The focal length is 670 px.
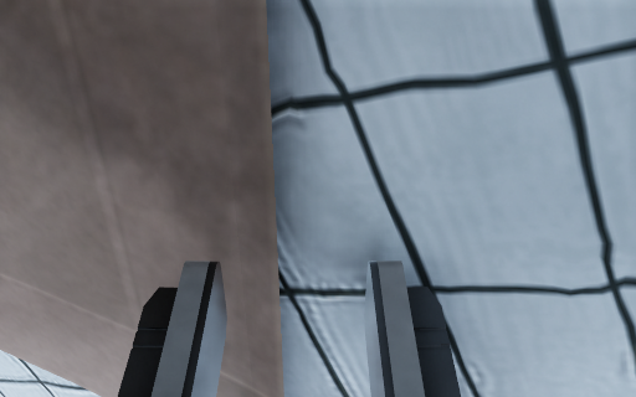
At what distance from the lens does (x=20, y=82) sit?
0.498 ft

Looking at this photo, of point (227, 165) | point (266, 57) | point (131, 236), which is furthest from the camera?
point (131, 236)

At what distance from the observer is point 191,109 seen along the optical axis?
0.131 metres

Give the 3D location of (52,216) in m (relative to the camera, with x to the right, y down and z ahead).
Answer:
(-0.072, 0.005, 0.181)

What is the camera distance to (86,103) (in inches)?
5.75

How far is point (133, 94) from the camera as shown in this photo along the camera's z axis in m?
0.137

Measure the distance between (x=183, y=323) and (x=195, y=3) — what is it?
0.188 ft

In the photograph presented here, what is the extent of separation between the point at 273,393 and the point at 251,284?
0.040 metres

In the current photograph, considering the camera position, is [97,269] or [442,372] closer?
[442,372]

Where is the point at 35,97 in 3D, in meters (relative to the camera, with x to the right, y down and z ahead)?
(-0.065, -0.023, 0.153)

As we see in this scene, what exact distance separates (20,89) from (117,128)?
0.090 ft

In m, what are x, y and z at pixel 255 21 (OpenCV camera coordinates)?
(-0.010, -0.029, 0.109)

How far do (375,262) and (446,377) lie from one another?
0.091ft

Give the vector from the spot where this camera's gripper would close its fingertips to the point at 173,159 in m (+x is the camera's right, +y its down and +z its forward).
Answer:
(-0.026, -0.032, 0.004)

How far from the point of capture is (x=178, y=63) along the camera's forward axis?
125mm

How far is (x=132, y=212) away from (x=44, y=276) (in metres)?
0.060

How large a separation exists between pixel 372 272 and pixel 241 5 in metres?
0.057

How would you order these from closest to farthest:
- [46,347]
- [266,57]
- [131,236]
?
[266,57], [131,236], [46,347]

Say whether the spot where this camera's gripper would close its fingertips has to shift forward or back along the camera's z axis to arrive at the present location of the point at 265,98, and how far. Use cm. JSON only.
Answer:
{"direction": "back", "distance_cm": 2.1}

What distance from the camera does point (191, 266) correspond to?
13.3 cm

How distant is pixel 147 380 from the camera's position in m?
0.117

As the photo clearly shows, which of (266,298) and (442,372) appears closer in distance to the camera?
(442,372)

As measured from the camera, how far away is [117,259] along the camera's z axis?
0.589 ft

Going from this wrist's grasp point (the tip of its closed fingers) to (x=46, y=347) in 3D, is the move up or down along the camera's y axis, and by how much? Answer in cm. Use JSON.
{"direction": "down", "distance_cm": 3.0}

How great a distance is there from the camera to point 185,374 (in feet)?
0.373

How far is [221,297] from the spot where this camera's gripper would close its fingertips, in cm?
1.6
